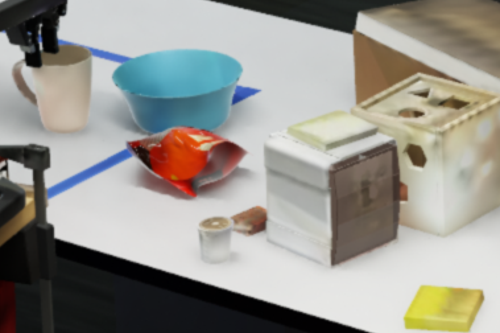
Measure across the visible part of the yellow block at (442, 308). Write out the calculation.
True size: about 8.1 cm
Edges: (409, 306), (478, 311)
Size in the image = sqrt((478 - 409)^2 + (311 - 306)^2) = 69 px
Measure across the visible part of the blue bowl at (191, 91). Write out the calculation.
True size: about 15.2 cm
Edges: (121, 93), (236, 87)
Size in the image = sqrt((236 - 121)^2 + (93 - 87)^2) = 115 px
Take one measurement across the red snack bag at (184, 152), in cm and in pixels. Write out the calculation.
True size: about 8.1 cm
Edges: (168, 182), (198, 128)
Size in the image = sqrt((198 - 168)^2 + (182 - 128)^2) = 62 px
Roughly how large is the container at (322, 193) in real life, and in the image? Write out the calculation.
True size: about 16.5 cm
Edges: (266, 198), (400, 198)
Size in the image = 400 - 266 = 134 px
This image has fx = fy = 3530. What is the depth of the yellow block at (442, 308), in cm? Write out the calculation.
Distance from the camera = focal length * true size / size in the image = 3530 * 8.1 / 69 = 414.4 cm
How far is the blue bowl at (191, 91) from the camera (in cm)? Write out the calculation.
Distance from the camera = focal length * true size / size in the image = 3530 * 15.2 / 115 = 466.6 cm
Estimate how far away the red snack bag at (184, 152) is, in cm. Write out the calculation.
Distance from the camera = focal length * true size / size in the image = 3530 * 8.1 / 62 = 461.2 cm
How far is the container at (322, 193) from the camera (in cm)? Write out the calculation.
Distance from the camera = focal length * true size / size in the image = 3530 * 16.5 / 134 = 434.7 cm
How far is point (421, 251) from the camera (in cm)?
430.3
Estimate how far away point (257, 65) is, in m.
4.901
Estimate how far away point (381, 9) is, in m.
4.673
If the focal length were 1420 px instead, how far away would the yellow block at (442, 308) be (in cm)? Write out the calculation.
Distance from the camera = focal length * true size / size in the image = 1420 * 8.1 / 69 = 166.7 cm
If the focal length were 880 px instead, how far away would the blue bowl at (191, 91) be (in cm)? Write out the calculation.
Distance from the camera = focal length * true size / size in the image = 880 * 15.2 / 115 = 116.3 cm
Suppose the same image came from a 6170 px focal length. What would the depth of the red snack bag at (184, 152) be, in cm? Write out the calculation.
Distance from the camera = focal length * true size / size in the image = 6170 * 8.1 / 62 = 806.1 cm
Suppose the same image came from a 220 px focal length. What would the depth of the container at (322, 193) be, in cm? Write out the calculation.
Distance from the camera = focal length * true size / size in the image = 220 * 16.5 / 134 = 27.1 cm
